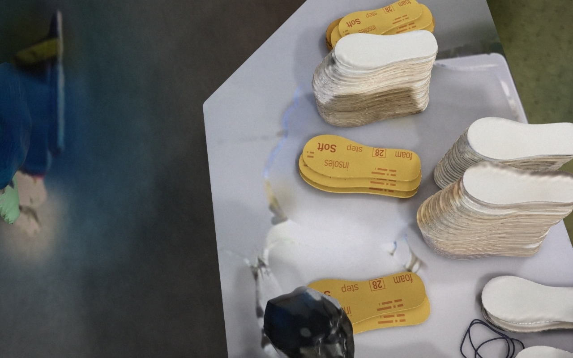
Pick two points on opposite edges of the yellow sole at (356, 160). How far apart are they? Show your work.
Real size ≈ 19.8 cm
Edges: (303, 149), (418, 173)
Size in the image = √((418 - 303)² + (173 - 149)²) = 117 px
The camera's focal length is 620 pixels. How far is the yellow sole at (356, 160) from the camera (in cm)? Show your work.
Distance from the camera = focal length × real size / size in the image = 620 × 19.8 / 117 = 104.9 cm
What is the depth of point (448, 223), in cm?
89.3
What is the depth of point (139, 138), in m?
1.99
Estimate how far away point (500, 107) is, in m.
1.10
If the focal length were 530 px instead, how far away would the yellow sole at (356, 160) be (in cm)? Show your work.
Distance from the camera = focal length × real size / size in the image = 530 × 19.8 / 117 = 89.7 cm
